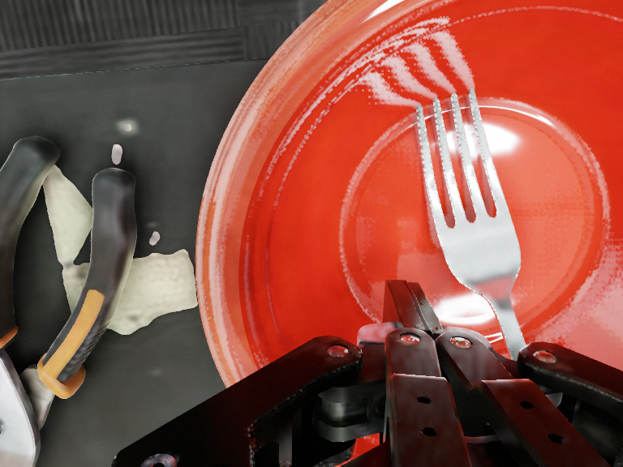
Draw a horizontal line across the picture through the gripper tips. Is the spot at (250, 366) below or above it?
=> The spot at (250, 366) appears below the gripper tips in the picture.
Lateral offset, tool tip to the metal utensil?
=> It comes to 2.6 cm to the right.
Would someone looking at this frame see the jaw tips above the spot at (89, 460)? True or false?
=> True.
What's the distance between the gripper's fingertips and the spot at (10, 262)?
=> The spot at (10, 262) is 13.7 cm away.
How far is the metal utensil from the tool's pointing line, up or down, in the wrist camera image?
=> 1.4 cm up relative to the gripper axis.
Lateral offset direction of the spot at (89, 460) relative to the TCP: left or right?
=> Left, judging by the image.
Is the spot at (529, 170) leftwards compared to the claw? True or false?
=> False.
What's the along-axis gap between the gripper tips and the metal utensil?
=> The metal utensil is 0.6 cm ahead.
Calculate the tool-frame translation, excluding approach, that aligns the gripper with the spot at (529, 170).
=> You'd move 4.6 cm to the right and 4.2 cm up.
